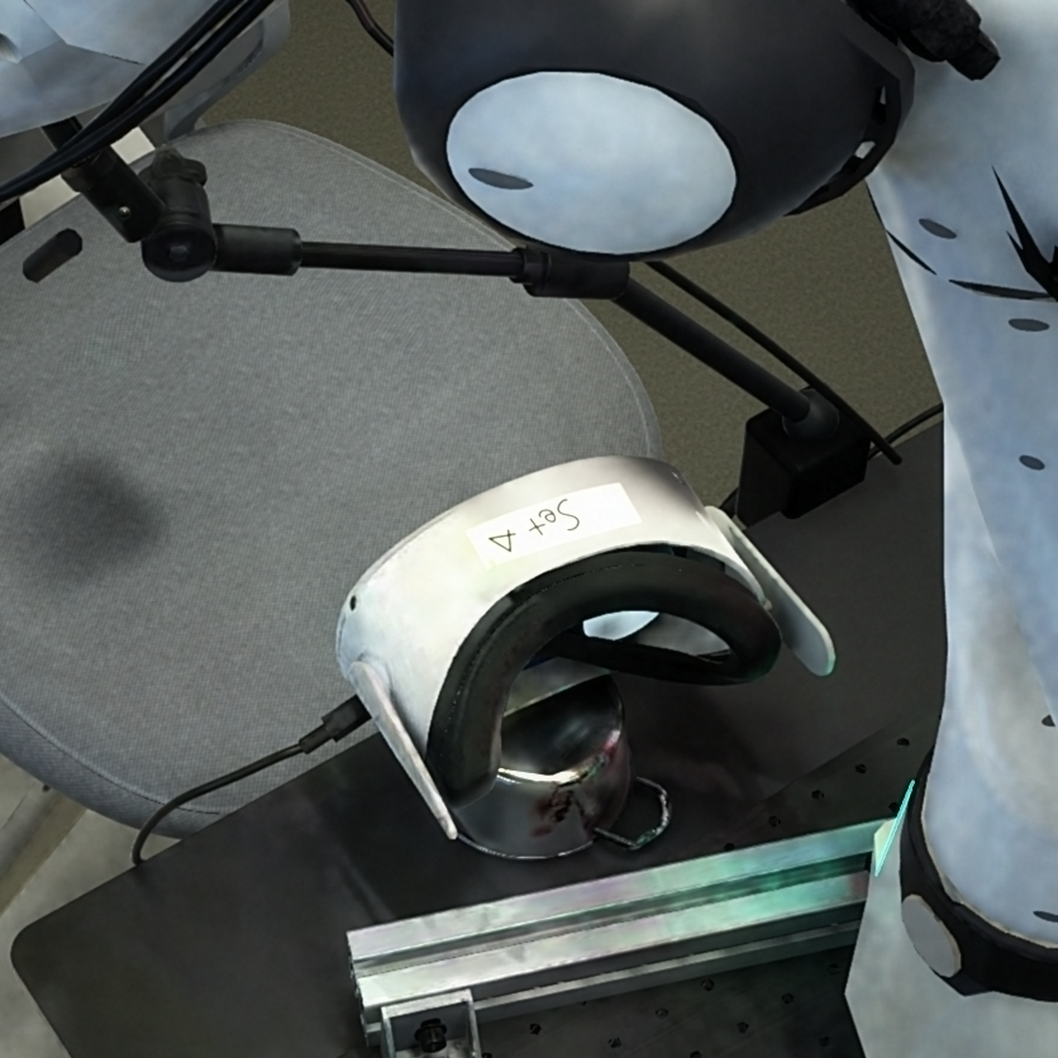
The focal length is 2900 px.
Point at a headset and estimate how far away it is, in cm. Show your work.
Pixel: (458, 659)
Edges: (298, 740), (749, 541)
Apparent size = √((749 − 298)² + (740 − 541)²) = 493 px
Actual size ≈ 22.1 cm
Distance from the camera = focal length × actual size / apparent size = 2900 × 22.1 / 493 = 130.0 cm
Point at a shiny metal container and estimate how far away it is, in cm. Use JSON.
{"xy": [571, 740], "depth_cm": 129.9}
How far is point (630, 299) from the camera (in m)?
1.296
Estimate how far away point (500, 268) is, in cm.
125.6
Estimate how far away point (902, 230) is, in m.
0.778
